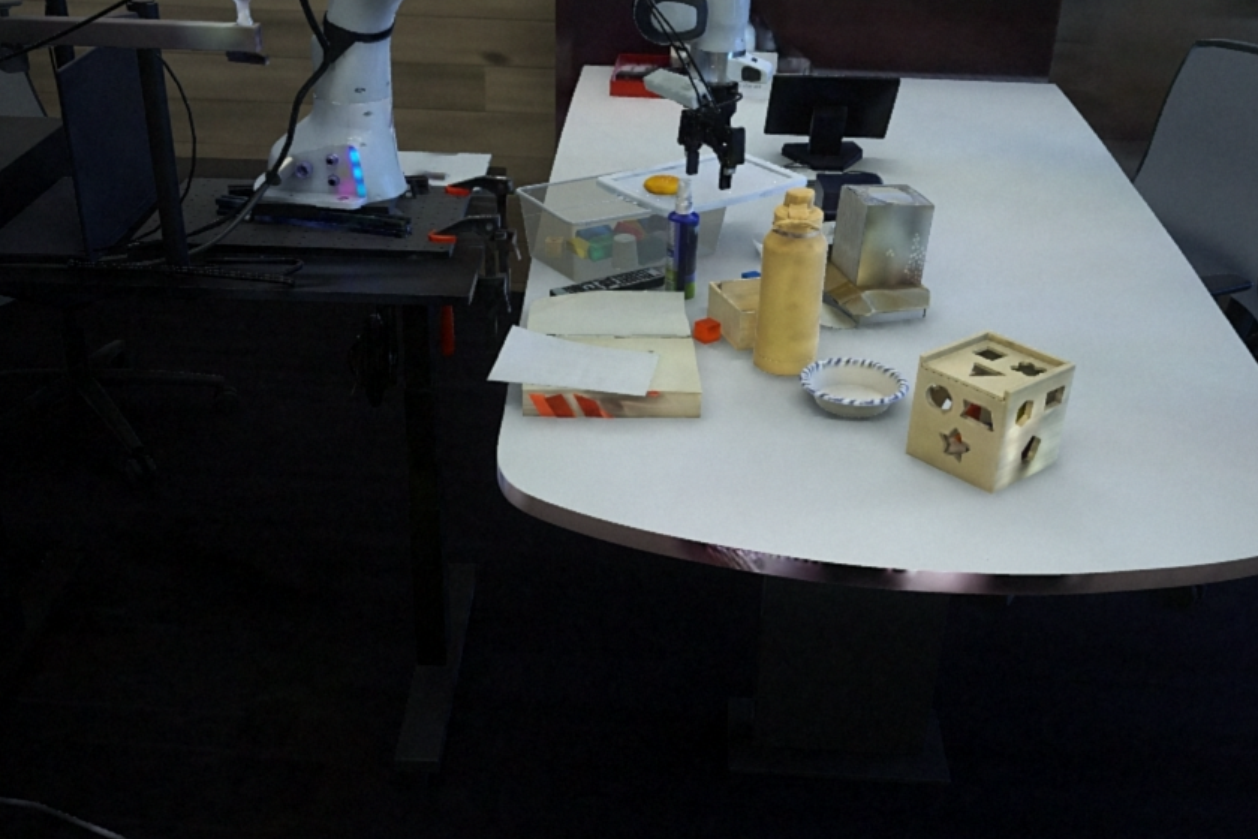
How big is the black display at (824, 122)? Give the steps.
Actual size ≈ 25.5 cm
Endpoints: (765, 121), (887, 125)
Apparent size = √((887 − 765)² + (125 − 121)²) = 122 px
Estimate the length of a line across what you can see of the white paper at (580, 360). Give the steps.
Actual size ≈ 21.6 cm
Endpoints: (500, 352), (654, 368)
Apparent size = √((654 − 500)² + (368 − 352)²) = 155 px
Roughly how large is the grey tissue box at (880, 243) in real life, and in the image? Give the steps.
Actual size ≈ 16.7 cm
Endpoints: (876, 284), (888, 184)
Apparent size = √((888 − 876)² + (284 − 184)²) = 101 px
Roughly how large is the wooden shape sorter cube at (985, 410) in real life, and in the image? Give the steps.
Actual size ≈ 19.5 cm
Endpoints: (913, 396), (1063, 427)
Apparent size = √((1063 − 913)² + (427 − 396)²) = 153 px
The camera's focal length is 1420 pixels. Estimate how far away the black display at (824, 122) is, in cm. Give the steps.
Depth = focal length × actual size / apparent size = 1420 × 25.5 / 122 = 296.8 cm
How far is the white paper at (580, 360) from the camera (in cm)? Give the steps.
Depth = focal length × actual size / apparent size = 1420 × 21.6 / 155 = 197.9 cm
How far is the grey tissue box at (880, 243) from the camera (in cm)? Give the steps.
Depth = focal length × actual size / apparent size = 1420 × 16.7 / 101 = 234.8 cm
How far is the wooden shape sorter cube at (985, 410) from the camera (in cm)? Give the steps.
Depth = focal length × actual size / apparent size = 1420 × 19.5 / 153 = 181.0 cm
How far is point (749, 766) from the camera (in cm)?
244.0
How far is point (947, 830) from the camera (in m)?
2.332
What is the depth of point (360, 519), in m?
3.144
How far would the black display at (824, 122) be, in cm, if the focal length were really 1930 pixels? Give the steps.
Depth = focal length × actual size / apparent size = 1930 × 25.5 / 122 = 403.4 cm
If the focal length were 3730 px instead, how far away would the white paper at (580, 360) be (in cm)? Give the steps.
Depth = focal length × actual size / apparent size = 3730 × 21.6 / 155 = 519.8 cm
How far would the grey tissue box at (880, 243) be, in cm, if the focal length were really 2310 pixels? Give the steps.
Depth = focal length × actual size / apparent size = 2310 × 16.7 / 101 = 382.0 cm
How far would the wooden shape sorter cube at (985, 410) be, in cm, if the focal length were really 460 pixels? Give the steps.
Depth = focal length × actual size / apparent size = 460 × 19.5 / 153 = 58.6 cm
